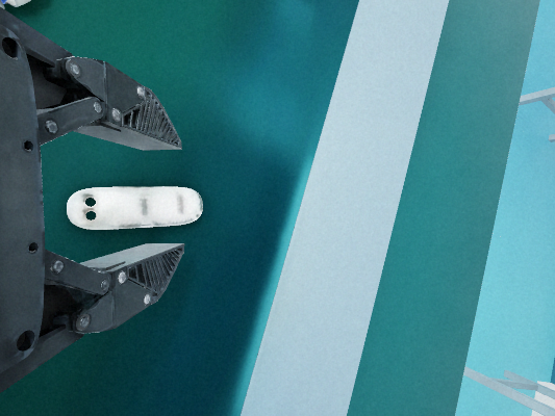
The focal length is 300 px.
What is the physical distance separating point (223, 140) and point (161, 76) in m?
0.07

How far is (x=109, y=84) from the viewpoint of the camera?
12.0 centimetres

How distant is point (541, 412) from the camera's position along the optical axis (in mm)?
1326

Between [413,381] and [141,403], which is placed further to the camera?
[413,381]

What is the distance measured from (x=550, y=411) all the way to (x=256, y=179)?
1771 mm

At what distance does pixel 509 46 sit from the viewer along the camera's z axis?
0.50 meters

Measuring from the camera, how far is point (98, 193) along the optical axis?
0.22m

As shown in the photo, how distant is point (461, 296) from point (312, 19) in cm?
42.2

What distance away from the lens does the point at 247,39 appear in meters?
0.28

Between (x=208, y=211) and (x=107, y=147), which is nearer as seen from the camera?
(x=107, y=147)

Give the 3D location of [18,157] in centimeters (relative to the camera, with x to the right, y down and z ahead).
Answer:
(-6.0, -1.2, 6.8)

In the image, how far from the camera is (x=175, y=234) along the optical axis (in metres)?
0.26

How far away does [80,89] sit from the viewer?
0.11 metres

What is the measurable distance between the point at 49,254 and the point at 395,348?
15.95 inches

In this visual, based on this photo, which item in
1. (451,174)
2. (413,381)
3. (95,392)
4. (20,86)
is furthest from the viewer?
(451,174)

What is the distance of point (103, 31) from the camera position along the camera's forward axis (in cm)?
22.8

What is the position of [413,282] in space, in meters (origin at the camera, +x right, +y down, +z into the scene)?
(0.177, 0.097, 0.403)

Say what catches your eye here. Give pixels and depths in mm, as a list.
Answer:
- white cover (161, 209): 244 mm
